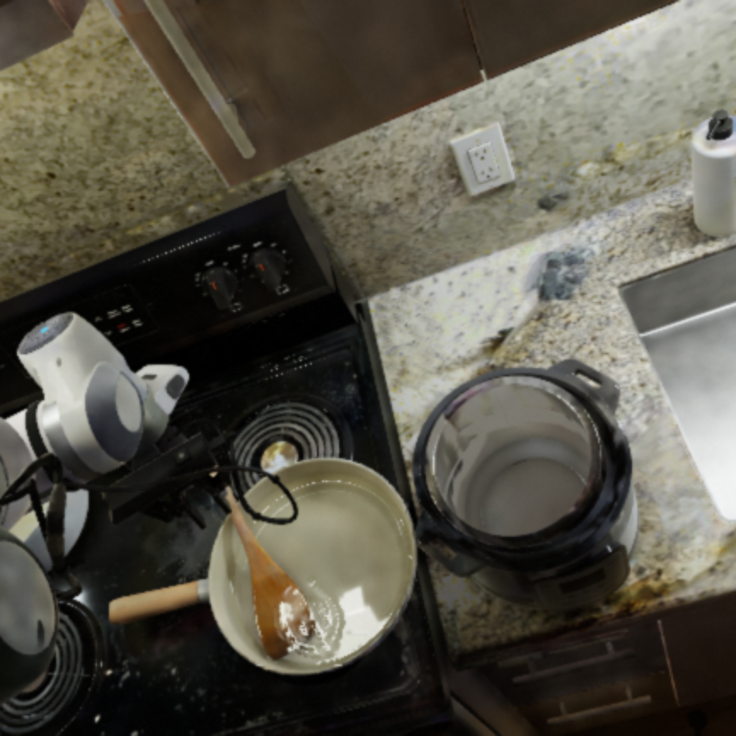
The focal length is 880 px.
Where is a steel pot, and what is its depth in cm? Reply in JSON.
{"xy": [486, 488], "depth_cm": 117.7}
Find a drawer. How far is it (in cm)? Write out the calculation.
Pixel: (636, 694)
Endpoints: (530, 722), (672, 689)
Apparent size = sqrt((672 - 530)^2 + (722 - 689)^2) = 146 px
True size ≈ 25.6 cm
Depth = focal length * true size / apparent size = 880 * 25.6 / 146 = 154.3 cm
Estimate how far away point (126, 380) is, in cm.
92.2
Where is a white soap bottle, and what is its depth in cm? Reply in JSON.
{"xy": [716, 189], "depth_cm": 120.2}
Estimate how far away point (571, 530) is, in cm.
97.5
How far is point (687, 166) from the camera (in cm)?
133.5
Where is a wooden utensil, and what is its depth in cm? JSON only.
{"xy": [263, 581], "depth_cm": 117.6}
